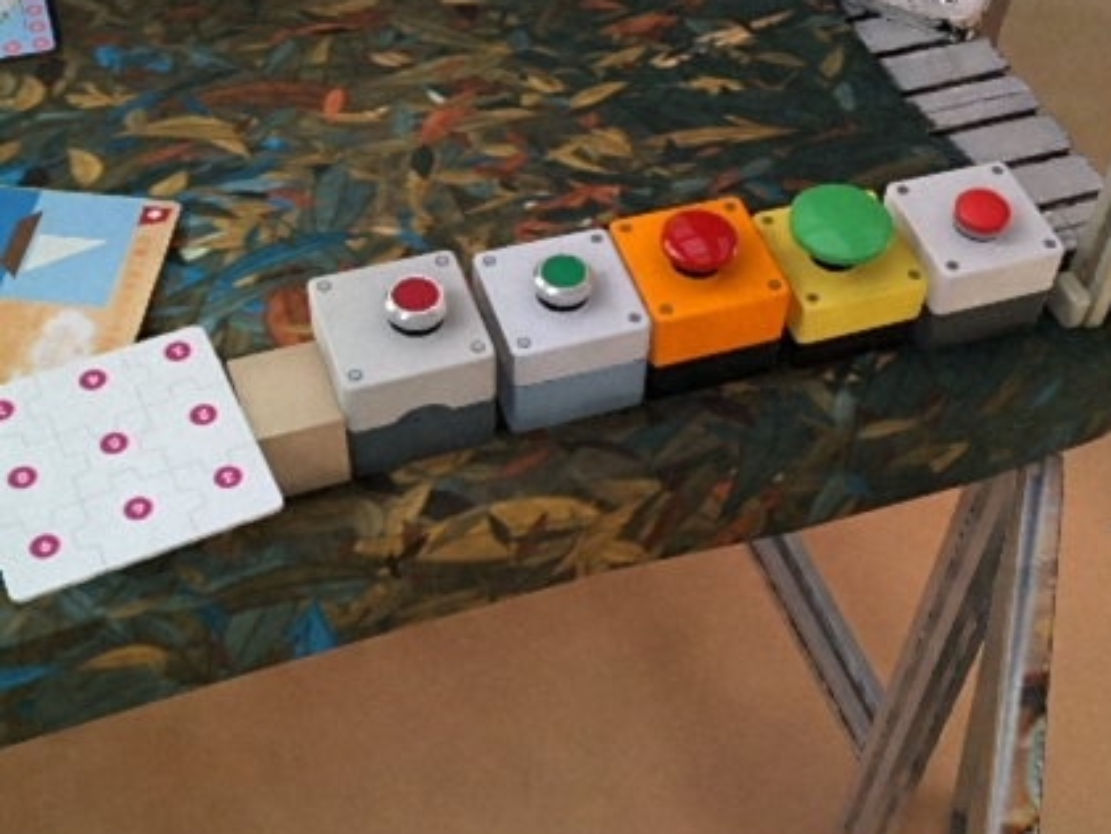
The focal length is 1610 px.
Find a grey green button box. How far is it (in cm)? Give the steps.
Location: (576, 288)
Endpoints: (546, 240), (586, 416)
Size in the image = √((586 − 546)² + (416 − 240)²) = 180 px
Real size ≈ 9.3 cm
Depth = focal length × real size / size in the image = 1610 × 9.3 / 180 = 83.2 cm
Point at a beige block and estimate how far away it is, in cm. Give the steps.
Location: (294, 449)
Endpoints: (270, 351), (316, 487)
Size in the image = √((316 − 270)² + (487 − 351)²) = 144 px
Real size ≈ 7.0 cm
Depth = focal length × real size / size in the image = 1610 × 7.0 / 144 = 78.3 cm
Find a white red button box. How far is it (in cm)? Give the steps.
Location: (977, 233)
Endpoints: (961, 169), (998, 334)
Size in the image = √((998 − 961)² + (334 − 169)²) = 169 px
Real size ≈ 9.4 cm
Depth = focal length × real size / size in the image = 1610 × 9.4 / 169 = 89.6 cm
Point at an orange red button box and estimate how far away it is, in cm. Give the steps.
Location: (690, 296)
Endpoints: (687, 206), (725, 384)
Size in the image = √((725 − 687)² + (384 − 206)²) = 182 px
Real size ≈ 9.9 cm
Depth = focal length × real size / size in the image = 1610 × 9.9 / 182 = 87.6 cm
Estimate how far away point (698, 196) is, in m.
0.951
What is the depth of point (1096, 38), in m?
1.684
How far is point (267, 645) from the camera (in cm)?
79.9
